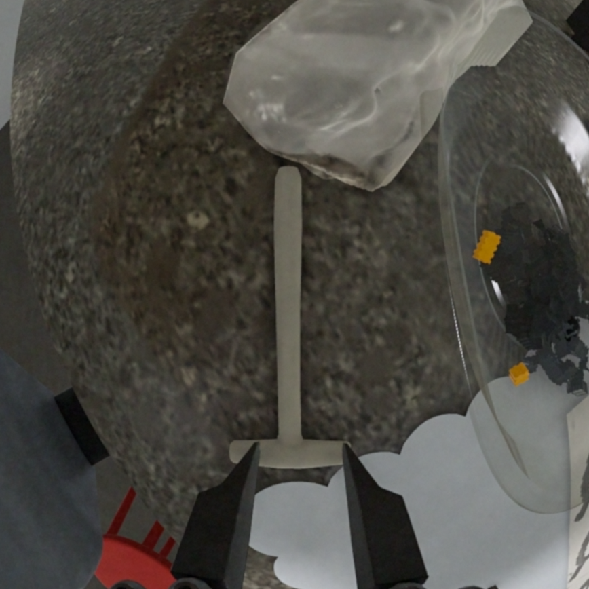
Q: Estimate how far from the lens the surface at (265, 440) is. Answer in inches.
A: about 5.0 inches
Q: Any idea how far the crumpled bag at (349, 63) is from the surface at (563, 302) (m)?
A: about 0.151 metres
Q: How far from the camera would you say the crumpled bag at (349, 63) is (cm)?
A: about 7.4 centimetres
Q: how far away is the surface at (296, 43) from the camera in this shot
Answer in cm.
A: about 9.5 centimetres
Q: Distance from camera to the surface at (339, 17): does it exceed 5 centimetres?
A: yep
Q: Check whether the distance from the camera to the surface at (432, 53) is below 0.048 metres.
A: nope
